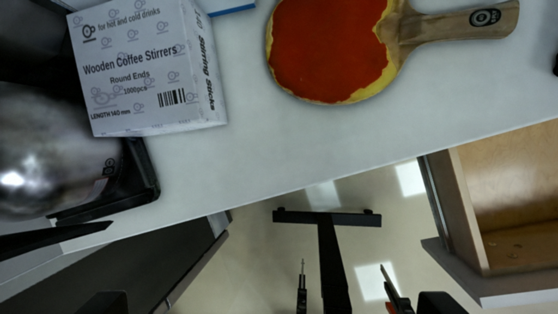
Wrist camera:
[request] Robot, how far forward along the gripper's axis is the red ping pong paddle at 335,44 from your fingertips, in mm? Just the number.
[reply] 173
[request] Which way should I jog the tool to line it up with the red ping pong paddle at 335,44, left or right?
[reply] right
[request] Please state the horizontal and vertical adjustment that aligns the gripper's axis with point 423,124. (Unit: mm) Just the number. Count right and up as positive.
[reply] +175, +65
[request] Across and up/down, how far is point 55,133 from where the TCP is pointing, in mm? Just the number. Count right and up as positive.
[reply] -241, +54
[request] In this picture, point 531,67 is left of the gripper or right?
[reply] right
[request] tcp to point 531,67 along the approach axis, how far
(Unit: mm) Just the number.
[reply] 149
